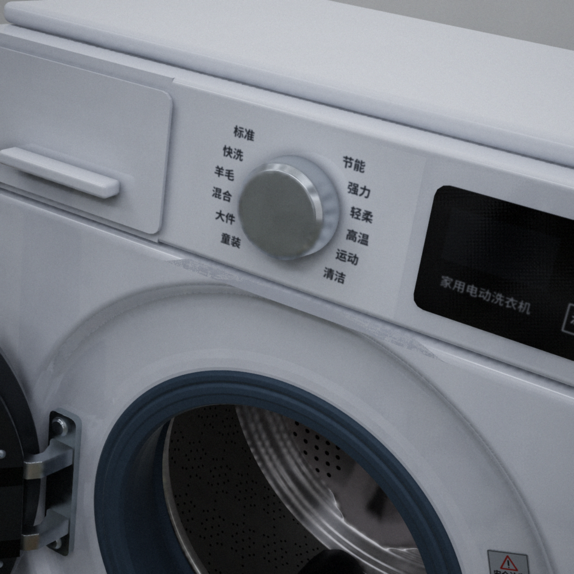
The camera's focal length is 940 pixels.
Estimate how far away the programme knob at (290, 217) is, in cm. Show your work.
Actual size ~ 6.3 cm
Opposite edges: (271, 158), (304, 256)
Size in pixels = sqrt((304 - 271)**2 + (256 - 158)**2) = 103 px
Distance from the camera = focal length * actual size / size in pixels = 940 * 6.3 / 103 = 57.5 cm
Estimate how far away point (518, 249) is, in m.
0.539
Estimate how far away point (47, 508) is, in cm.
82.9
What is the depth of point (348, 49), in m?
0.733
